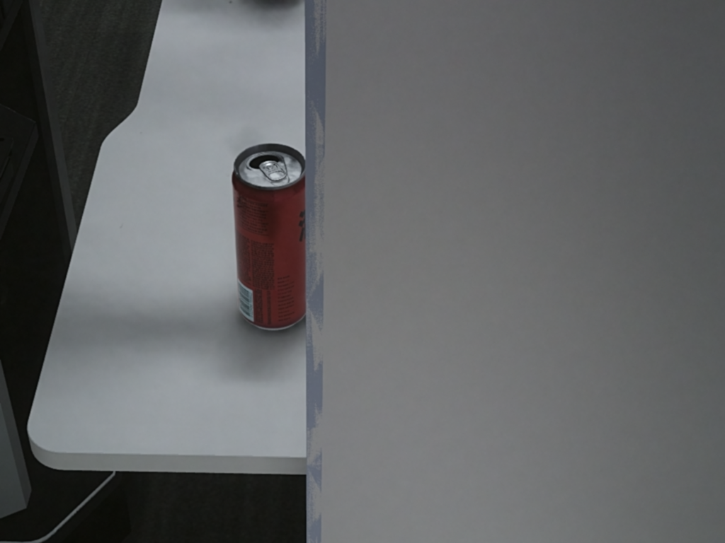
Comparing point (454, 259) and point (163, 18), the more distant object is point (163, 18).
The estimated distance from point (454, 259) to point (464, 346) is 7cm.
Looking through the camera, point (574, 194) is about 68cm away.
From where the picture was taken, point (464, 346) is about 76cm away.
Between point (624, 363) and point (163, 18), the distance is 76cm.
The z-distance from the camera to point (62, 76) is 259cm.
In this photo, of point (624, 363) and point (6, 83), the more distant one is point (6, 83).
